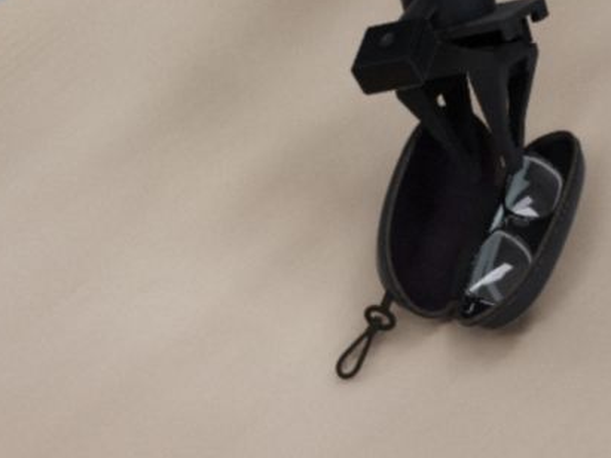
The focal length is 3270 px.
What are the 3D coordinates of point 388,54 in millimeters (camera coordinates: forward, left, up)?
(1938, -49, 103)

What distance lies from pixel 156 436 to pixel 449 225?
0.248 metres

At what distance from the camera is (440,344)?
79.12 inches

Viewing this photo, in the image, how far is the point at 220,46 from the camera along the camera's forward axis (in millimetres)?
2196

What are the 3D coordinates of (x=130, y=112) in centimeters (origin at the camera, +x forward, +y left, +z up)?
(215.2, 11.5, 7.7)

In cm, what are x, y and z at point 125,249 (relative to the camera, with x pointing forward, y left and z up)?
(206.6, 11.4, -1.3)

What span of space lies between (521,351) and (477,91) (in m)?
0.162

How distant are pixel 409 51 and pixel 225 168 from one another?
0.742 ft

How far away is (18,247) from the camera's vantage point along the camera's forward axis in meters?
2.067

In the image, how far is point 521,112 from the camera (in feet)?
6.689

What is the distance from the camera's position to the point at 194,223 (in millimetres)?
2081

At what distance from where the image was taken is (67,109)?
2.154 meters

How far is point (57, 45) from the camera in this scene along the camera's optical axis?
2.197 meters

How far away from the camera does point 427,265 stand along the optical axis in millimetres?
2049

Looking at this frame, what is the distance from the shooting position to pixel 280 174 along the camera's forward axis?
6.928 feet

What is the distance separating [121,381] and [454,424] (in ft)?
0.671
